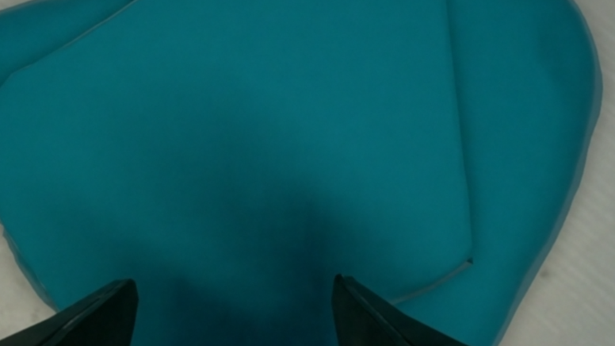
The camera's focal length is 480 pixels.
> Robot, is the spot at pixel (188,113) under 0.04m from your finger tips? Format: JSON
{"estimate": false}
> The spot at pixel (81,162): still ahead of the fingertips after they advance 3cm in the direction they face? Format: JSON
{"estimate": true}
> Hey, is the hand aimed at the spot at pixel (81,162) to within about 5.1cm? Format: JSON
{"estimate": false}
